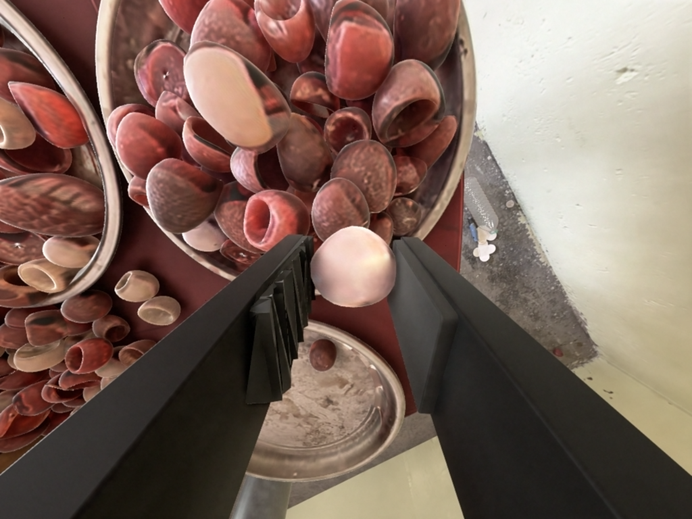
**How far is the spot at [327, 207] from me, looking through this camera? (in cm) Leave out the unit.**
11

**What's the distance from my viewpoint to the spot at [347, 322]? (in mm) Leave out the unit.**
229

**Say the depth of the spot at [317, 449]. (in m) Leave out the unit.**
0.30

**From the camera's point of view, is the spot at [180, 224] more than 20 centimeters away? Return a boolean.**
false

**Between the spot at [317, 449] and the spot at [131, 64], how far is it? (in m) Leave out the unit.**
0.45

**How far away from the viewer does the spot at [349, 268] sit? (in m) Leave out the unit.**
0.06

